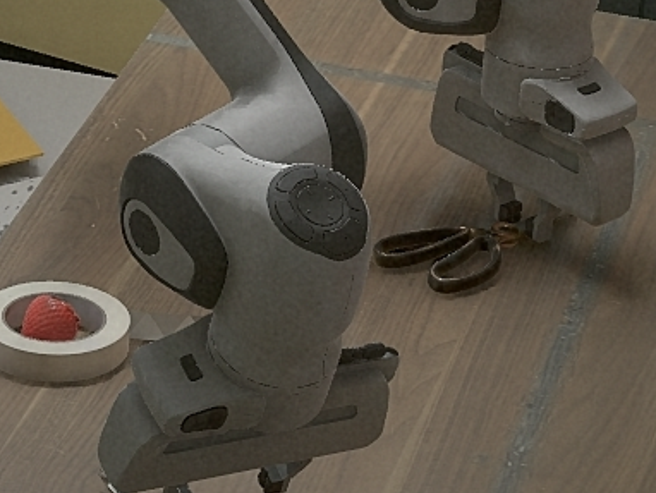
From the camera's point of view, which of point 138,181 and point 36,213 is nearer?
point 138,181

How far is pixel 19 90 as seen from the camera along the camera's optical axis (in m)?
5.266

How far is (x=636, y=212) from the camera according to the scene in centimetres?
362.0

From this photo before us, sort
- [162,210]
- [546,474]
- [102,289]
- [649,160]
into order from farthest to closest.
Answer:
[649,160], [102,289], [546,474], [162,210]

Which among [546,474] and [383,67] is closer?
[546,474]

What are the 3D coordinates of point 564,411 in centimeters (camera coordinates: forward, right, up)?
(331.3, 18.0, -12.6)

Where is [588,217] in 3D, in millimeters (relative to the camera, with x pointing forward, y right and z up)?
(3478, 209, 23)

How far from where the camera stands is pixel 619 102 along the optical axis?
3459 mm

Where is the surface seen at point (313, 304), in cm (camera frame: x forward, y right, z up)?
(276.2, -0.9, -3.7)

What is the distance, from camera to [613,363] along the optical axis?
338.6 cm

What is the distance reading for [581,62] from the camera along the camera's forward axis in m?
3.465

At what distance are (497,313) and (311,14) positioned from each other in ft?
1.870

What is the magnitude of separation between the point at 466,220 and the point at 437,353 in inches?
9.08

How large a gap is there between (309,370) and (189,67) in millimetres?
1029

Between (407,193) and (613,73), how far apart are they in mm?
322

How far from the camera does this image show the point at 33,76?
530.2cm

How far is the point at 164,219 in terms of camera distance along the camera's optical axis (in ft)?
9.150

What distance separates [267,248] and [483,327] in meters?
0.698

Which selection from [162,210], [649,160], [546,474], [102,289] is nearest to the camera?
[162,210]

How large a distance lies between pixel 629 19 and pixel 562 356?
65.1cm

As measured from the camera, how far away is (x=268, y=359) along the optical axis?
280.6cm

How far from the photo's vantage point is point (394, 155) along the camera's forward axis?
3685 mm
